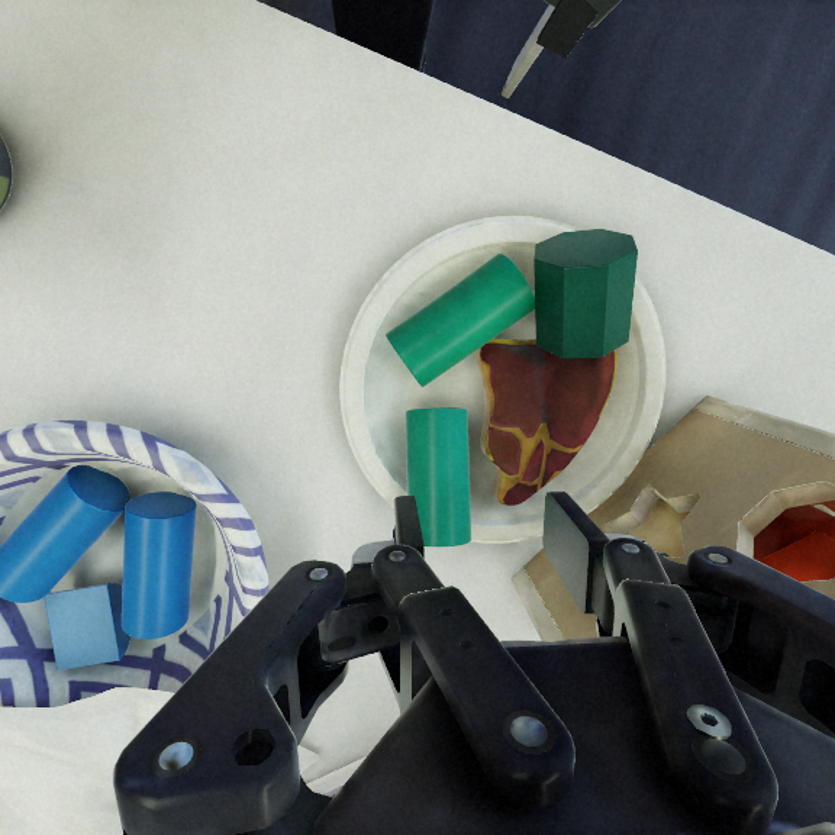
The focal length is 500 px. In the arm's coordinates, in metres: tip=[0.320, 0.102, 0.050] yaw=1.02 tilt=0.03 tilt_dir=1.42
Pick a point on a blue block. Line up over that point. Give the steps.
Blue block: pixel (74, 622)
Where the gripper would land: (453, 466)
Offset right in the picture ~ -0.177 m
Offset up in the picture ~ -0.076 m
Picture right, in the arm's axes = (cos(yaw), sin(yaw)) = (cos(1.02), sin(1.02)) = (0.523, 0.852)
Picture up, in the arm's axes = (-sin(yaw), cos(yaw)) = (-0.852, 0.523)
Move = offset right * picture right + offset up * picture up = -0.177 * (0.523, 0.852) + (-0.076) * (-0.852, 0.523) = (-0.028, -0.191) m
Goal = tip + move = (0.320, 0.102) + (-0.028, -0.191) = (0.292, -0.089) m
Length of the move = sqrt((-0.028)**2 + (-0.191)**2) = 0.193 m
Lined up before the move (within 0.02 m)? 0.193 >= 0.02, so no
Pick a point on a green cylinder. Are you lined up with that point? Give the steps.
Green cylinder: pixel (437, 441)
Where the gripper would land: (453, 466)
Offset right in the picture ~ -0.007 m
Offset up in the picture ~ 0.011 m
Picture right, in the arm's axes = (cos(yaw), sin(yaw)) = (cos(1.02), sin(1.02)) = (0.523, 0.852)
Picture up, in the arm's axes = (-sin(yaw), cos(yaw)) = (-0.852, 0.523)
Move = offset right * picture right + offset up * picture up = -0.007 * (0.523, 0.852) + 0.011 * (-0.852, 0.523) = (-0.013, 0.000) m
Goal = tip + move = (0.320, 0.102) + (-0.013, 0.000) = (0.307, 0.102) m
Length of the move = sqrt((-0.013)**2 + 0.000**2) = 0.013 m
Lined up (within 0.02 m)? 0.013 < 0.02, so yes
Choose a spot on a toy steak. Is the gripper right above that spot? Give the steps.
Toy steak: pixel (560, 419)
Where the gripper would land: (453, 466)
Offset right in the picture ~ 0.054 m
Offset up in the picture ~ 0.015 m
Picture right, in the arm's axes = (cos(yaw), sin(yaw)) = (cos(1.02), sin(1.02)) = (0.523, 0.852)
Picture up, in the arm's axes = (-sin(yaw), cos(yaw)) = (-0.852, 0.523)
Move = offset right * picture right + offset up * picture up = 0.054 * (0.523, 0.852) + 0.015 * (-0.852, 0.523) = (0.015, 0.054) m
Goal = tip + move = (0.320, 0.102) + (0.015, 0.054) = (0.335, 0.156) m
Length of the move = sqrt(0.015**2 + 0.054**2) = 0.056 m
Lined up (within 0.02 m)? 0.056 >= 0.02, so no
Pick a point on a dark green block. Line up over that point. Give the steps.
Dark green block: pixel (595, 268)
Where the gripper would land: (453, 466)
Offset right in the picture ~ 0.048 m
Offset up in the picture ~ 0.082 m
Picture right, in the arm's axes = (cos(yaw), sin(yaw)) = (cos(1.02), sin(1.02)) = (0.523, 0.852)
Picture up, in the arm's axes = (-sin(yaw), cos(yaw)) = (-0.852, 0.523)
Move = offset right * picture right + offset up * picture up = 0.048 * (0.523, 0.852) + 0.082 * (-0.852, 0.523) = (-0.045, 0.084) m
Goal = tip + move = (0.320, 0.102) + (-0.045, 0.084) = (0.275, 0.186) m
Length of the move = sqrt((-0.045)**2 + 0.084**2) = 0.095 m
Lined up before the move (within 0.02 m)? 0.095 >= 0.02, so no
